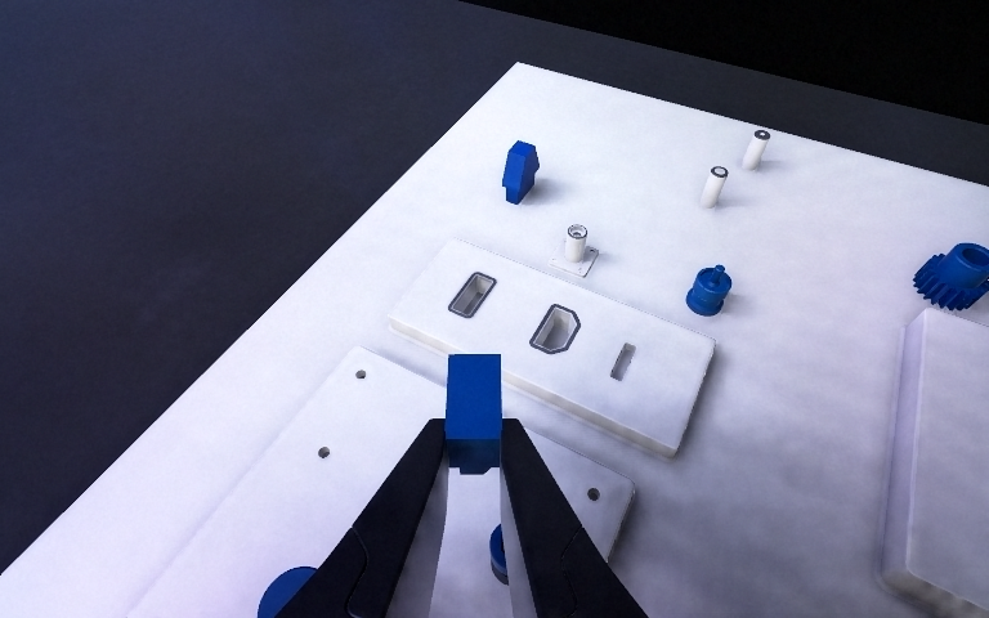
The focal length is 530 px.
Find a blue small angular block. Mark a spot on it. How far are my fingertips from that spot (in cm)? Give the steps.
Where the fingertips would meet: pixel (469, 435), depth ≈ 12.1 cm
Blue small angular block: pixel (524, 155), depth ≈ 24.0 cm
Ahead = object depth - fingertip depth = 24.0 - 12.1 = 11.9 cm
Right of the fingertips ≈ 1.9 cm
Down from the fingertips ≈ -9.8 cm
Straight-line distance = sqrt(ahead^2 + right^2 + down^2) = sqrt(11.9^2 + 1.9^2 + (-9.8)^2) = 15.5 cm
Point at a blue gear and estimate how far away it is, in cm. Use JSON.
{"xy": [967, 278], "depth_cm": 20.7}
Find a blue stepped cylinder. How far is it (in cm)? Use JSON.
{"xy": [707, 278], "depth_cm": 21.1}
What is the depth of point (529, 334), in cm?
20.2
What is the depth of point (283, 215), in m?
0.27
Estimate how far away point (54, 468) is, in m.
0.19
